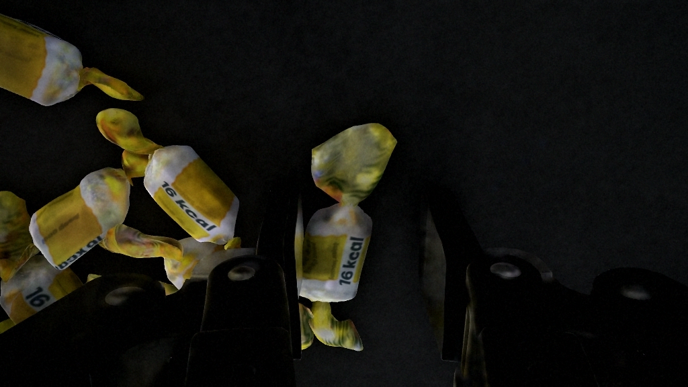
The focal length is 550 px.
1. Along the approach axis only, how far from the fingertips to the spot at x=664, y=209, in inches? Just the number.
0.3
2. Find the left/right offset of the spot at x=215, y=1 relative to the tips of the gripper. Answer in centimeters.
left: 3.4
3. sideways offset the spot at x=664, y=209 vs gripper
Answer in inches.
right: 3.1
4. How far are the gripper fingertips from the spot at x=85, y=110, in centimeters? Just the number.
7.3
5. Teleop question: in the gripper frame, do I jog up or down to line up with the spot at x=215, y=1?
up
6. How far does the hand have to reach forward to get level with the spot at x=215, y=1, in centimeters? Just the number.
0.6
